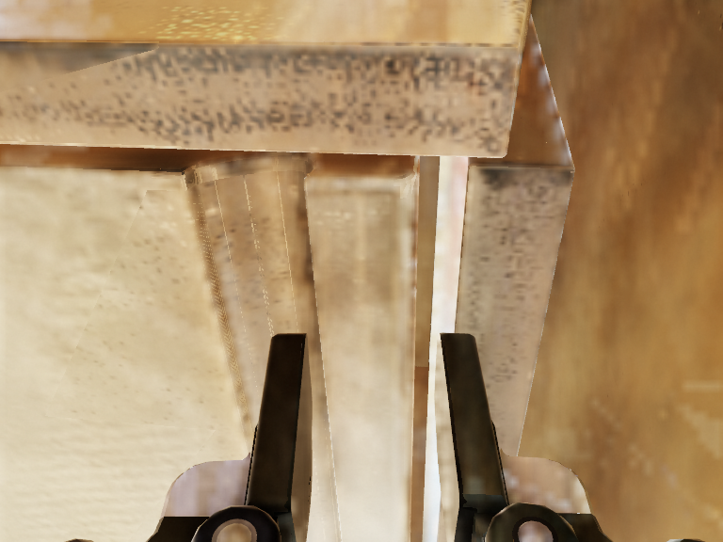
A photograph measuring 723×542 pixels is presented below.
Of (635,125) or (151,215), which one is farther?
(635,125)

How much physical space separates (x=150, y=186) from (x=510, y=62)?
7.1cm

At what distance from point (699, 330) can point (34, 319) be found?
378 millimetres

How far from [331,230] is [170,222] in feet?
0.108

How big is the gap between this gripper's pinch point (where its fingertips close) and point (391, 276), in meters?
0.019

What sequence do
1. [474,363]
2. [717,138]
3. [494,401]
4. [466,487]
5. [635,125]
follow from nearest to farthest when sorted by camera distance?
1. [466,487]
2. [474,363]
3. [494,401]
4. [717,138]
5. [635,125]

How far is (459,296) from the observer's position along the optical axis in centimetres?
13.6

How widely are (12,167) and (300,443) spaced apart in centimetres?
7.9

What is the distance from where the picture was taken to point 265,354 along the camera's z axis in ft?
0.530

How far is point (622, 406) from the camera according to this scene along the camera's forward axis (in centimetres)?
54.9

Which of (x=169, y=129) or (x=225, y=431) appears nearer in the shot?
(x=169, y=129)

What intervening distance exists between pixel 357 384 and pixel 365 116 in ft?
0.226

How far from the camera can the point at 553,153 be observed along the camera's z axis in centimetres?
11.9

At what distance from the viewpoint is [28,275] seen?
146 millimetres

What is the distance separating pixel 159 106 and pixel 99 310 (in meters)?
0.057

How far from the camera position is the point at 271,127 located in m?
0.116

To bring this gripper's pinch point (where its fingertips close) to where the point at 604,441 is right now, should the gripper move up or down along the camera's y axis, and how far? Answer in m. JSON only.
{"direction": "down", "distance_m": 0.137}

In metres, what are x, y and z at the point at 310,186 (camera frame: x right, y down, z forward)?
(-0.010, -0.016, 0.122)

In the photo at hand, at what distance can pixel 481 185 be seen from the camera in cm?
11.9

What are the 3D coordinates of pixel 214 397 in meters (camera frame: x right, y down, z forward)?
(-0.037, 0.032, 0.166)

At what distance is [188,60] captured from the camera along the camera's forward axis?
11.0 cm

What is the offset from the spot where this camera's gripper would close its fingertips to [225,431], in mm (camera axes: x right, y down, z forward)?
(-39, 23, 45)

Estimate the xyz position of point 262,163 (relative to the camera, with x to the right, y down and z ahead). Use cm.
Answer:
(-2.0, -2.1, 12.9)

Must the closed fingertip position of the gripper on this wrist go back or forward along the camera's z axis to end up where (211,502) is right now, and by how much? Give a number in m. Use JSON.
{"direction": "back", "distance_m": 0.034}

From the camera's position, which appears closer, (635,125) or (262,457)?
(262,457)

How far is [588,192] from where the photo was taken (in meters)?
0.707

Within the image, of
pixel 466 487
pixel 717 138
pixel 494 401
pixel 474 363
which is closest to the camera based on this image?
pixel 466 487
